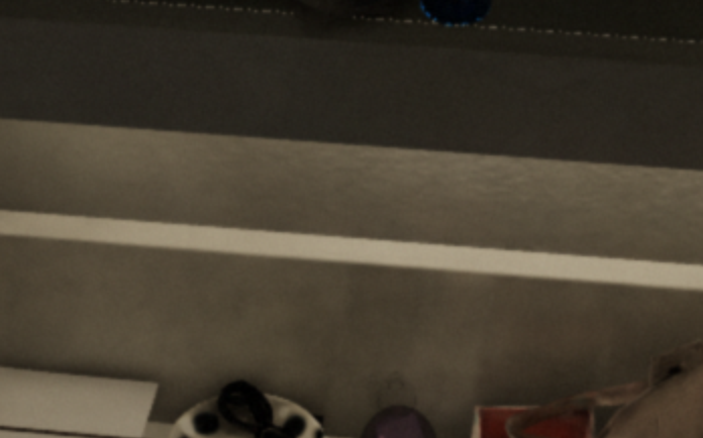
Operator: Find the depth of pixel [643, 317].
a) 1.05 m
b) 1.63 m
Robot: b
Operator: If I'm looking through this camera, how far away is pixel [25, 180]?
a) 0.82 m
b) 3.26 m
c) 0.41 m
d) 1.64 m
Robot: d
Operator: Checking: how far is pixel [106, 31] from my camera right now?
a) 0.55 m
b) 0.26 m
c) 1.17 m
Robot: c
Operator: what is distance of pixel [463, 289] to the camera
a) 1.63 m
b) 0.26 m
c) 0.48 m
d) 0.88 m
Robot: a
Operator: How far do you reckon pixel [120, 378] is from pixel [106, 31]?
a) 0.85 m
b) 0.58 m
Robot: b
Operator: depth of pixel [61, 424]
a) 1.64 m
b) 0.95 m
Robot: a
